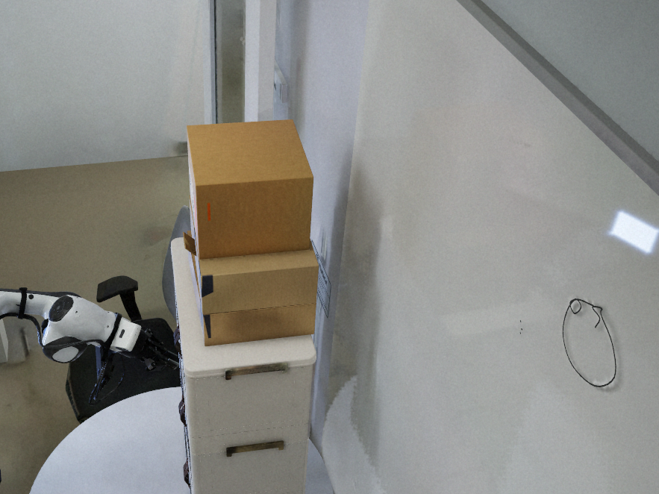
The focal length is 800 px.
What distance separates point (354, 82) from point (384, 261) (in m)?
0.41

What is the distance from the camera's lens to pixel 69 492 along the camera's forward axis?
2.39 metres

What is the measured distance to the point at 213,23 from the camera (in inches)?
110.64

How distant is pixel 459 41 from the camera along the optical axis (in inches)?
50.39

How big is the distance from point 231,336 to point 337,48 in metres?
0.72

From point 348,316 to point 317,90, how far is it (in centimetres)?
60.0

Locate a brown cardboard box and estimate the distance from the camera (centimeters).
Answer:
[277,274], 169.0 centimeters

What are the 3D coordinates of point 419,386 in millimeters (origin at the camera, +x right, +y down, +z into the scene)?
(181, 282, 1638)

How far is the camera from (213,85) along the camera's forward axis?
9.701 ft

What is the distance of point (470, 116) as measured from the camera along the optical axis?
4.175ft

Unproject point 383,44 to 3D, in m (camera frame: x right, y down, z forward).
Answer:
(0.108, -0.406, 1.611)

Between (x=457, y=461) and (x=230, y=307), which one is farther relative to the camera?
(x=230, y=307)

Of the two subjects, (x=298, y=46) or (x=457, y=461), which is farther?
(x=298, y=46)

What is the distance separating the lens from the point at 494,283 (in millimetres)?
1260

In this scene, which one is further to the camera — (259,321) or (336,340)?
(336,340)

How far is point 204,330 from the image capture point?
1.74 m

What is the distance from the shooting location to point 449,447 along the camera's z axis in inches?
59.71

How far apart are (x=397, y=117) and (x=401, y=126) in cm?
2.5
